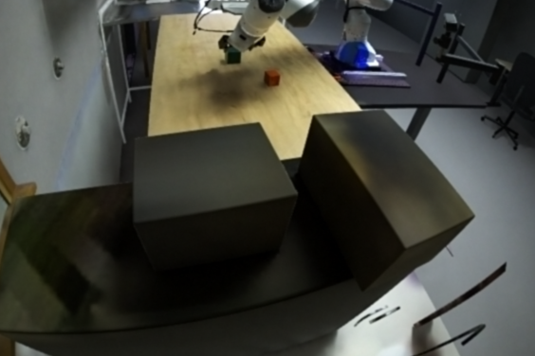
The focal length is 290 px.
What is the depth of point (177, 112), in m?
0.771
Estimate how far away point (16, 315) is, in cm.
14.9
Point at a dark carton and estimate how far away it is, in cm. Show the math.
Pixel: (233, 180)
Endpoints: (132, 206), (293, 183)
Size in pixels = √((293 - 132)² + (206 - 183)²) = 163 px
True size ≈ 10.6 cm
Depth = focal length × true size / size in pixels = 290 × 10.6 / 163 = 18.9 cm
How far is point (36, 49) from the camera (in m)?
0.622
